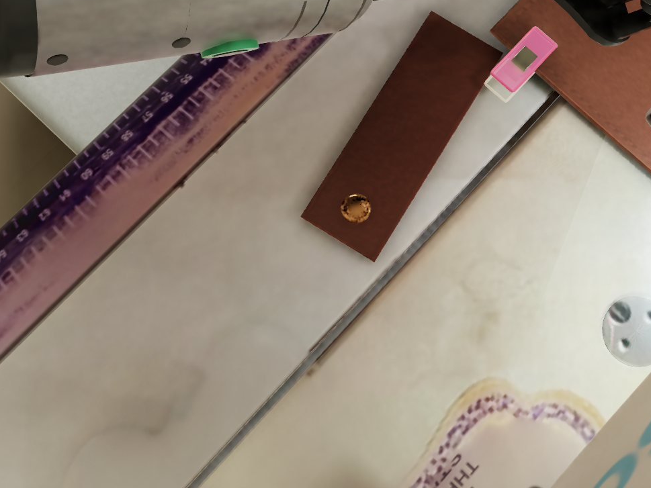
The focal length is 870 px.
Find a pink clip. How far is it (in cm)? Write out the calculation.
Position in the image: (535, 46)
Edge pixels: (493, 93), (546, 35)
Apparent size = sqrt((546 - 493)^2 + (93 - 35)^2) = 79 px
Real size ≈ 2.8 cm
Distance from the camera = focal length * real size / apparent size = 870 * 2.8 / 79 = 30.8 cm
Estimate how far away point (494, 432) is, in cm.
28.5
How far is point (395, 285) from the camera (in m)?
0.294
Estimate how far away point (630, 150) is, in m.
0.304
